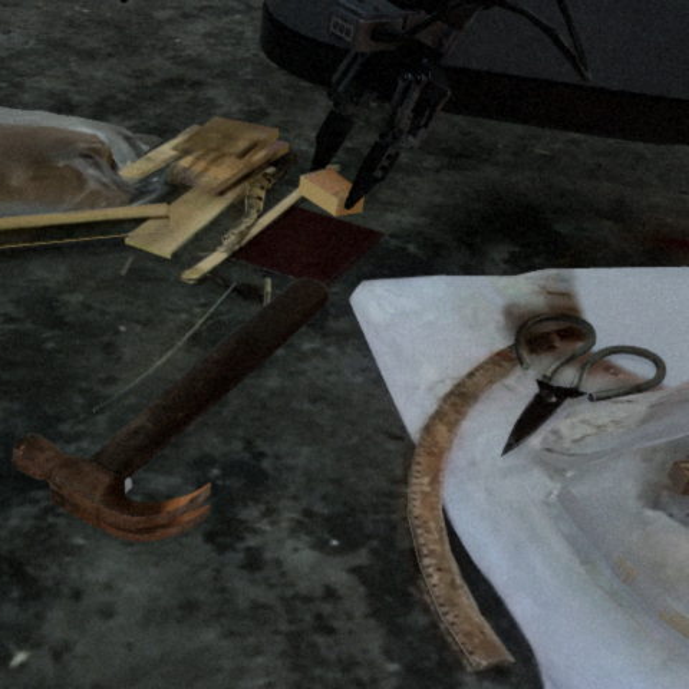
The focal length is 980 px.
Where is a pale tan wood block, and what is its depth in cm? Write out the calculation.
Pixel: (326, 181)
Edges: (304, 173), (361, 210)
Size in the image = √((361 - 304)² + (210 - 173)²) = 68 px
True size ≈ 5.7 cm
Distance from the camera = focal length · true size / size in the image = 980 · 5.7 / 68 = 82.1 cm
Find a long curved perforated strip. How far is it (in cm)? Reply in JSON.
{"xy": [478, 643], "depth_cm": 55.5}
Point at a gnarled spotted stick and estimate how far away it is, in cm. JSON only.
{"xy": [264, 174], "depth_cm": 96.4}
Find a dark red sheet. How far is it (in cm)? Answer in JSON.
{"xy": [296, 247], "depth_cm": 89.0}
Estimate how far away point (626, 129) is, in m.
0.992
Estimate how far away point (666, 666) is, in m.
0.552
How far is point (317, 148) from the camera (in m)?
0.819
